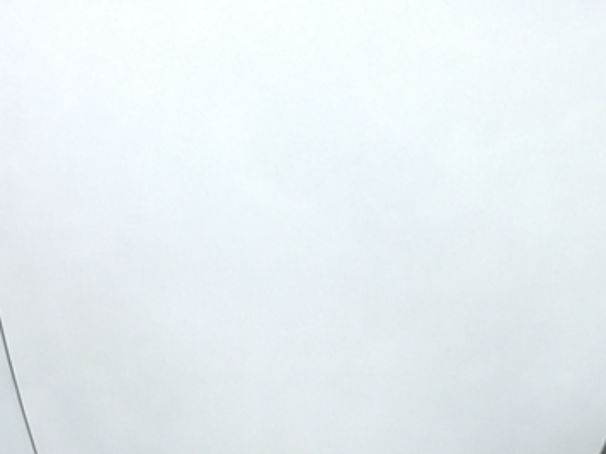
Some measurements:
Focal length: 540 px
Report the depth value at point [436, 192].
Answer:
0.247 meters
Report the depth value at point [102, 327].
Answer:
0.306 meters
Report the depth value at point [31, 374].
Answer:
0.331 meters
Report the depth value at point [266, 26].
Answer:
0.235 meters
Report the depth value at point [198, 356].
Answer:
0.299 meters
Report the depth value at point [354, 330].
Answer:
0.276 meters
